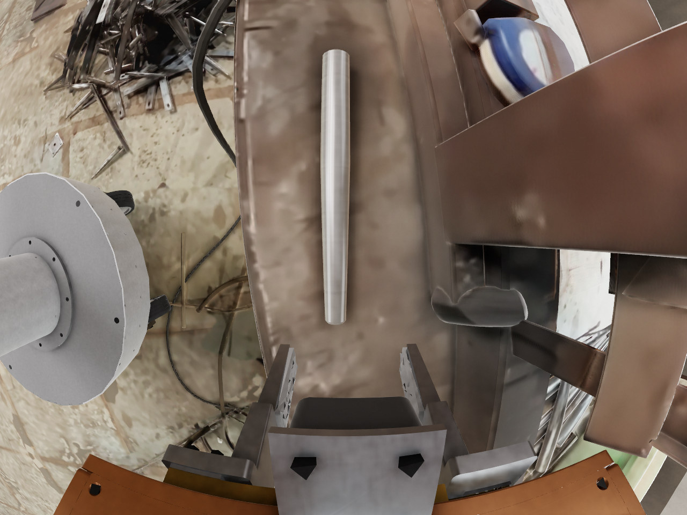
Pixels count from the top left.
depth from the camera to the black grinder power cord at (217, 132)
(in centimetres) approximately 26.1 cm
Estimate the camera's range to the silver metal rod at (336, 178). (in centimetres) approximately 14.2 cm
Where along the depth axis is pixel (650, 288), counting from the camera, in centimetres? approximately 5.5 cm
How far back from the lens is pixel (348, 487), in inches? approximately 1.5 in
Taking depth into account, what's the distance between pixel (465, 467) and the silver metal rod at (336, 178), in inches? approximately 5.1 in
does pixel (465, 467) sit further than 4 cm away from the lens yes
